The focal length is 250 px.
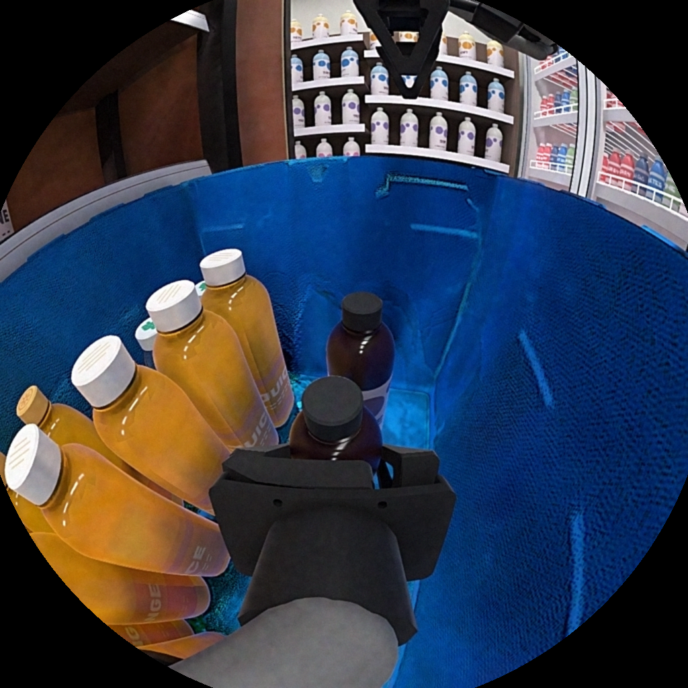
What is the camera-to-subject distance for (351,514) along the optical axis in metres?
0.08

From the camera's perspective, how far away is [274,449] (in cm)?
12.6

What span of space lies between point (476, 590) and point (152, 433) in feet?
0.70

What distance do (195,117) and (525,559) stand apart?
628mm

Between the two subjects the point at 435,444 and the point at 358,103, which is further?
the point at 358,103

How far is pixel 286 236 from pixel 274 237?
0.02 m

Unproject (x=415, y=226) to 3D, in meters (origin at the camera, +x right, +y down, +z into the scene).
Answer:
(0.073, -0.120, 0.232)

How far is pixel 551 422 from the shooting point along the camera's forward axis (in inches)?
3.54

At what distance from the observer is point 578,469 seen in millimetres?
62

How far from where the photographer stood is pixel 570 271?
0.290 feet

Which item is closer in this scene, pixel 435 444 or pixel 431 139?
pixel 435 444

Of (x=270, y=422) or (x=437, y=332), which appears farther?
(x=437, y=332)

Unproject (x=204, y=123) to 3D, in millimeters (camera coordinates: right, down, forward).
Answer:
(-227, -360, 256)

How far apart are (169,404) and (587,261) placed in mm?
235

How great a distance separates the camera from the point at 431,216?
22.3 cm

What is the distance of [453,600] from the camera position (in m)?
0.10

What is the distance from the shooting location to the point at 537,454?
0.09m
